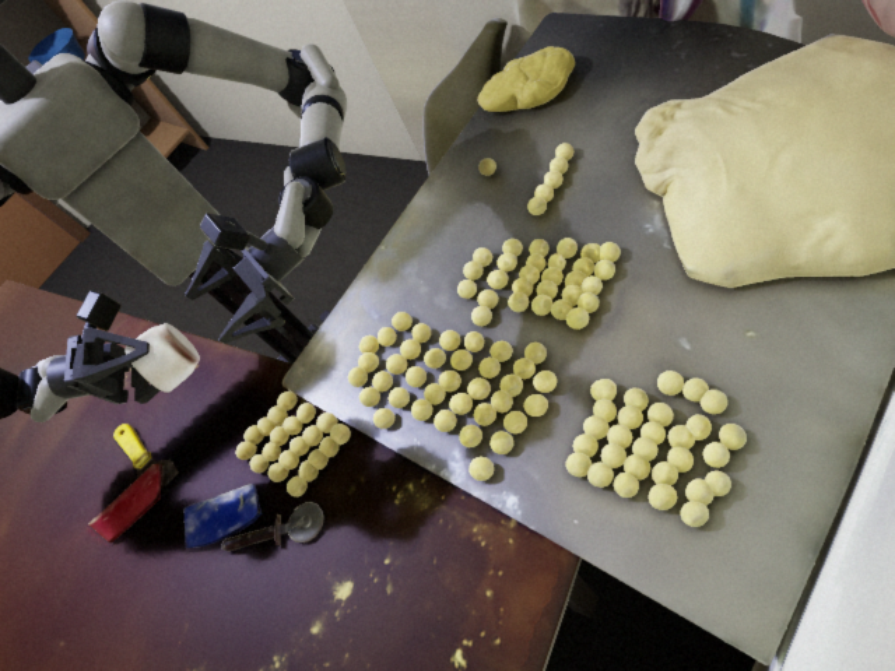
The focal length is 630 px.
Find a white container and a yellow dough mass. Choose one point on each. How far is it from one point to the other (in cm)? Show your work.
White container: at (167, 368), depth ~ 77.2 cm
Yellow dough mass: at (534, 78), depth ~ 120.8 cm
Gap across the image ~ 73.9 cm
Depth gap = 120.8 - 77.2 = 43.6 cm
Total distance = sqrt(gap across the image**2 + depth gap**2) = sqrt(73.9**2 + 43.6**2) = 85.8 cm
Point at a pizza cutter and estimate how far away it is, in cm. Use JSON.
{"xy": [305, 530], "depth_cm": 93.3}
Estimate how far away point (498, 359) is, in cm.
95.9
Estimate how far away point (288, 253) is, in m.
0.80
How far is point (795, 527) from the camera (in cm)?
74.2
